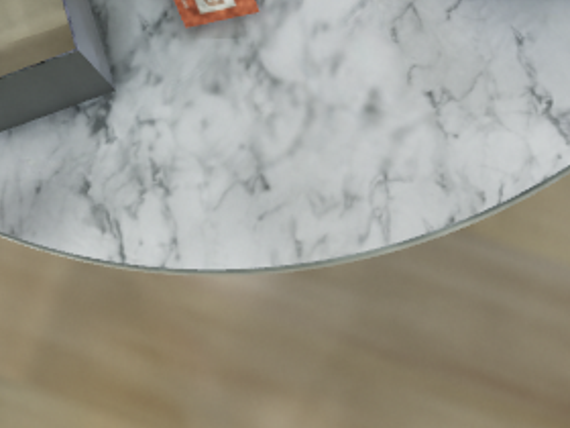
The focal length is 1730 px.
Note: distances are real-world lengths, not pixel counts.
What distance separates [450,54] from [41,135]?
1.126 ft

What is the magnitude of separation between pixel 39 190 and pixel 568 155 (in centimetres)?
43.0

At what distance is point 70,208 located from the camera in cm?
141.2

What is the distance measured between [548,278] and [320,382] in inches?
11.84

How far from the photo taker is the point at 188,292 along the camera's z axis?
2129 mm

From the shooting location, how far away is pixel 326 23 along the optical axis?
4.622 feet

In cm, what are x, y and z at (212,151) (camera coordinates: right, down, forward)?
(-5.9, -5.0, 140.2)

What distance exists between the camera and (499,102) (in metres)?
1.373

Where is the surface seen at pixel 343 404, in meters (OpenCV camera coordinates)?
(0.070, 0.228, 2.073)

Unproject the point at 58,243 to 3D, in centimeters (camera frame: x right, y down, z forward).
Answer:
(-18.5, 2.4, 140.7)

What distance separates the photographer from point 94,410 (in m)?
2.117

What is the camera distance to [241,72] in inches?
55.59

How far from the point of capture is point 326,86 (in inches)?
55.04

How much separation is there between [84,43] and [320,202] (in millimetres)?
225

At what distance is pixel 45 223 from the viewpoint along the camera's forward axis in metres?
1.413

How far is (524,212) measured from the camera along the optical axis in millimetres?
2087
